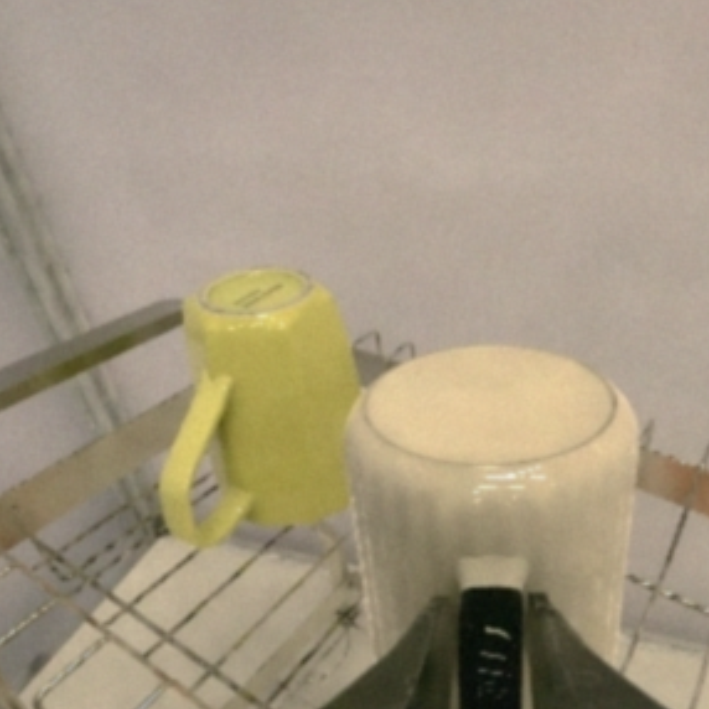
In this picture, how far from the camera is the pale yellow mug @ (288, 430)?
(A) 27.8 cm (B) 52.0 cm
(A) 27.8 cm
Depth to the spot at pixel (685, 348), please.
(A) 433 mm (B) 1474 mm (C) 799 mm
(A) 433 mm
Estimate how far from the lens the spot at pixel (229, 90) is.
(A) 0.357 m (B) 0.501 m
(B) 0.501 m
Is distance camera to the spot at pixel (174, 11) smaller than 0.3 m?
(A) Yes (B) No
(B) No
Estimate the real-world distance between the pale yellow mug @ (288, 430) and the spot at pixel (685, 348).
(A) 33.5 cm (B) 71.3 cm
(A) 33.5 cm
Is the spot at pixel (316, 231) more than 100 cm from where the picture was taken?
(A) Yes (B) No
(B) No
